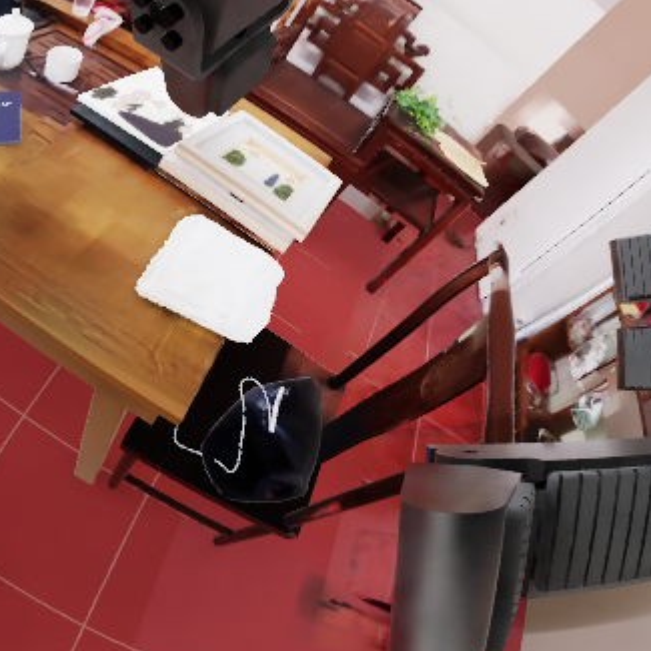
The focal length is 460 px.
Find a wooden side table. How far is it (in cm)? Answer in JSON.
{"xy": [411, 187], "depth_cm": 188.7}
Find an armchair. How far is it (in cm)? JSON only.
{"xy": [301, 109], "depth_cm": 155.6}
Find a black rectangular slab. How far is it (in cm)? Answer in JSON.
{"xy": [123, 141], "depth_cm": 66.6}
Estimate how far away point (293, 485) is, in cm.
77.6
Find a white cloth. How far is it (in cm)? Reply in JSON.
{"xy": [211, 295], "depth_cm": 63.3}
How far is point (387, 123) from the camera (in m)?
1.431
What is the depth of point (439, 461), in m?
0.072
